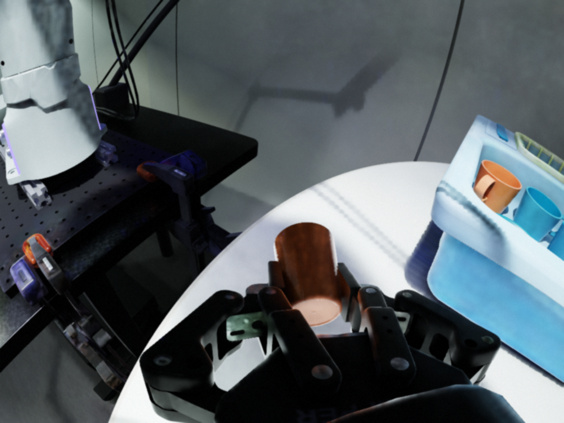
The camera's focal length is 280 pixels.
find the forward offset of the yellow green basket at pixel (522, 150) from the fingertips along the gripper's axis

3.5 in.

how far left or right do the fingers have to go to be in line with the yellow green basket

12.0 in to the right.

How far above or below the gripper's pointing line does the yellow green basket sit in the in-hand camera?

3.8 in up.

